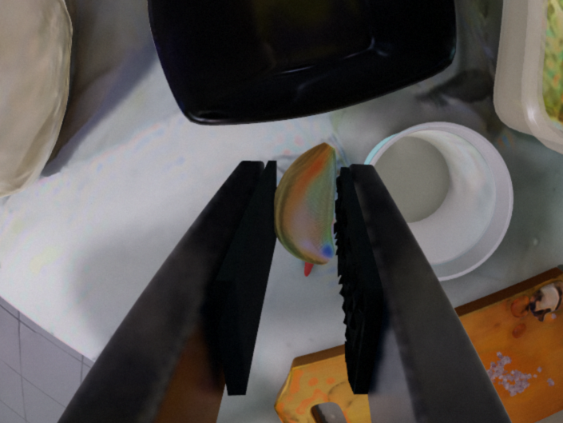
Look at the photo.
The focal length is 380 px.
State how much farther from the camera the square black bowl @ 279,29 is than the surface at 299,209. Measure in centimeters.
roughly 13.2 cm
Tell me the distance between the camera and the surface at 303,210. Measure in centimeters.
roughly 8.5 cm
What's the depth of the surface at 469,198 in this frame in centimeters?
roughly 18.4 cm
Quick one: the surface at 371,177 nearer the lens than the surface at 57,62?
yes
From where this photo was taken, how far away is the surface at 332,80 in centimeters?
roughly 18.6 cm
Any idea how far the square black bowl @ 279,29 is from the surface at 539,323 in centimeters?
roughly 26.5 cm
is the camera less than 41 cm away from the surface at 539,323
yes
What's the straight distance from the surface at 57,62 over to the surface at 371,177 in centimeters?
roughly 21.0 cm
